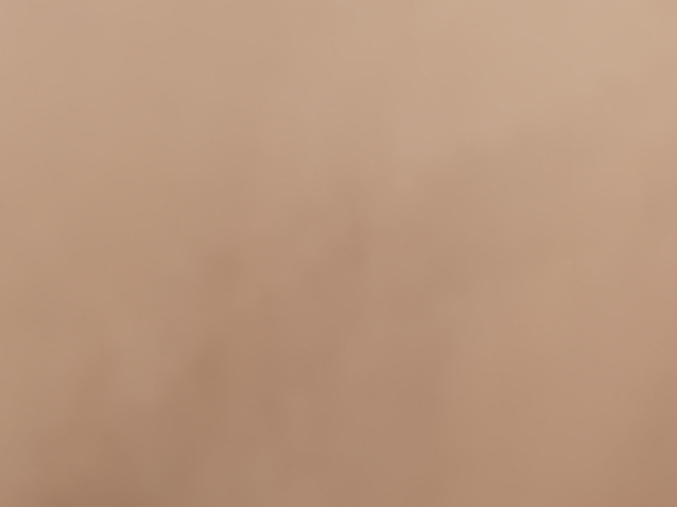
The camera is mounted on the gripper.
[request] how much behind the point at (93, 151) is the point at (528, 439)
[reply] 2.0 centimeters.
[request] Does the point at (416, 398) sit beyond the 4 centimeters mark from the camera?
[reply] Yes.
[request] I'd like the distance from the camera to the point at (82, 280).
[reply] 8.5 centimeters.
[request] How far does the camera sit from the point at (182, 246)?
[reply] 8.8 centimeters.
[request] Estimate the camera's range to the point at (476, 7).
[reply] 9.4 centimeters.
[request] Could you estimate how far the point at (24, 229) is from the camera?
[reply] 8.3 centimeters.
